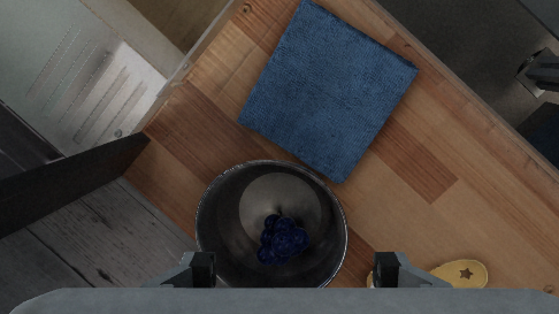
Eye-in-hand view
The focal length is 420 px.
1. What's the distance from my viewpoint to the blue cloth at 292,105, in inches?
13.1
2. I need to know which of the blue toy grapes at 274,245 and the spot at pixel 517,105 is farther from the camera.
spot at pixel 517,105
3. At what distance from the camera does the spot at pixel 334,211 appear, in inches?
13.7
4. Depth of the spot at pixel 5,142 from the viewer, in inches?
12.9
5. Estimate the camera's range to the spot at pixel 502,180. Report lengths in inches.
12.9
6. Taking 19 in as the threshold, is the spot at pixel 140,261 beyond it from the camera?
No
